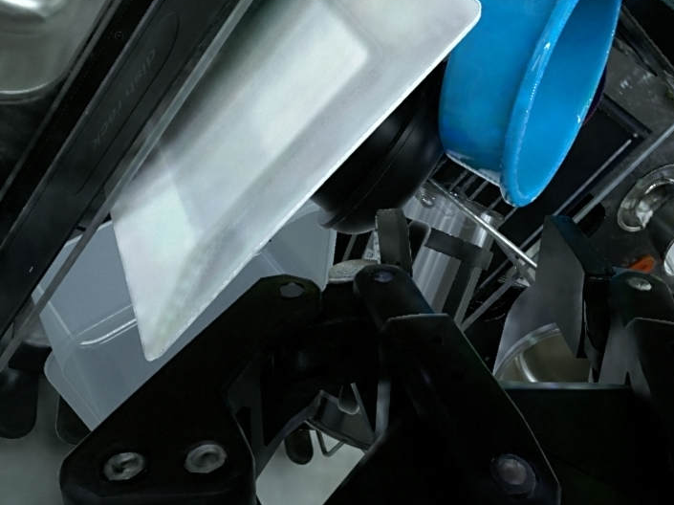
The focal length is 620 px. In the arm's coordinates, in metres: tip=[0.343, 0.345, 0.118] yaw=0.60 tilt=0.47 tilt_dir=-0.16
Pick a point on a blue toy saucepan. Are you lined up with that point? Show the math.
Blue toy saucepan: pixel (532, 26)
Going straight down, the gripper lands at: (369, 102)
Error right in the picture ≈ 0.069 m
Error up in the picture ≈ 0.019 m
Picture right, in the arm's axes = (cos(yaw), sin(yaw)) = (cos(0.60), sin(0.60)) = (0.825, 0.565)
Picture up, in the arm's axes = (-sin(yaw), cos(yaw)) = (-0.565, 0.825)
Move = error right · picture right + error up · picture up = 0.069 · (0.825, 0.565) + 0.019 · (-0.565, 0.825) = (0.046, 0.055) m
Target = tip + move = (0.343, 0.345) + (0.046, 0.055) = (0.389, 0.400) m
Distance to move = √(0.046² + 0.055²) = 0.072 m
Lined up (within 0.02 m)? 0.072 ≥ 0.02, so no
